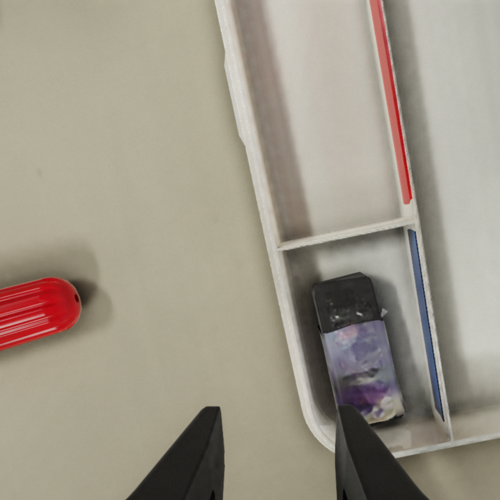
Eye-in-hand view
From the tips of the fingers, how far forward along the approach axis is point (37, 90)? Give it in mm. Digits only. 89
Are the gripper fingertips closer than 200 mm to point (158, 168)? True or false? true
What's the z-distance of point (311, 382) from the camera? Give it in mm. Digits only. 173
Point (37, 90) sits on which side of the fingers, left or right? left
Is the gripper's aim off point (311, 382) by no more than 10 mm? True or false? false
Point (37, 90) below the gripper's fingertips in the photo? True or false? false
